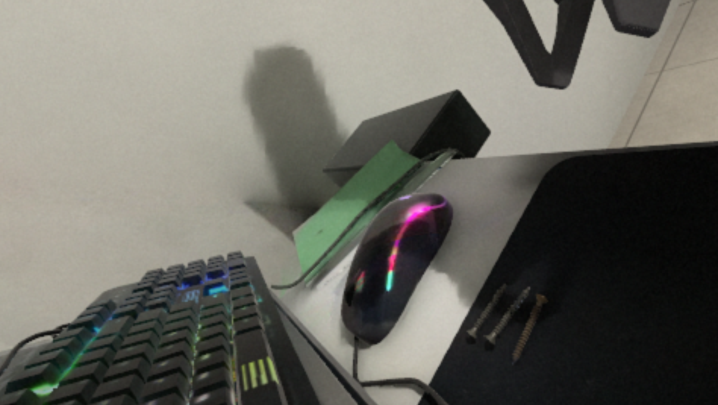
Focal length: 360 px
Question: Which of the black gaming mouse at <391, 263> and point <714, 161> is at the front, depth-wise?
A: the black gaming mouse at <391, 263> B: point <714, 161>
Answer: B

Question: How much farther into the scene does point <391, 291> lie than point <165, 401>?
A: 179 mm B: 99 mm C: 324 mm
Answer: B

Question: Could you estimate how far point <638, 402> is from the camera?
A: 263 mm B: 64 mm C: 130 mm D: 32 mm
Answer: C

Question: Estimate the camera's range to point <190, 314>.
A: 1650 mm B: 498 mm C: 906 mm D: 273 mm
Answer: D

